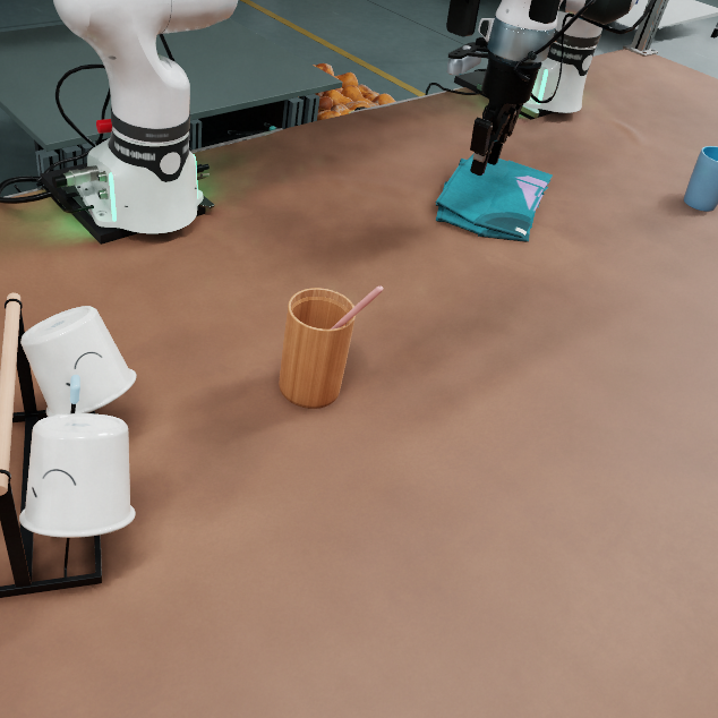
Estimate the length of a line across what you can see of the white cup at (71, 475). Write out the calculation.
Real size ≈ 8.4 cm
Edge pixels: (28, 475), (128, 475)
Size in the image = 128 - 28 = 100 px
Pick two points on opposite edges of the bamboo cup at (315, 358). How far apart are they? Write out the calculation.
Real size ≈ 14.8 cm
Edge pixels: (309, 408), (324, 289)
Size in the image = √((324 - 309)² + (408 - 289)²) = 120 px
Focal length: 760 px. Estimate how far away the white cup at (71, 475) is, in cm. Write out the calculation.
Depth = focal length · real size / size in the image = 760 · 8.4 / 100 = 63.8 cm
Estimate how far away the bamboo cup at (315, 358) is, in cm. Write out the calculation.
Depth = focal length · real size / size in the image = 760 · 14.8 / 120 = 93.7 cm
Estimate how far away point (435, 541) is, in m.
0.804
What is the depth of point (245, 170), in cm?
138.5
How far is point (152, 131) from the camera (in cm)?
106.2
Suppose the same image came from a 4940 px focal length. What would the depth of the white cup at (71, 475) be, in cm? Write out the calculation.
Depth = focal length · real size / size in the image = 4940 · 8.4 / 100 = 415.0 cm
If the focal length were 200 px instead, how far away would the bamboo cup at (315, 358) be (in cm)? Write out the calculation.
Depth = focal length · real size / size in the image = 200 · 14.8 / 120 = 24.7 cm
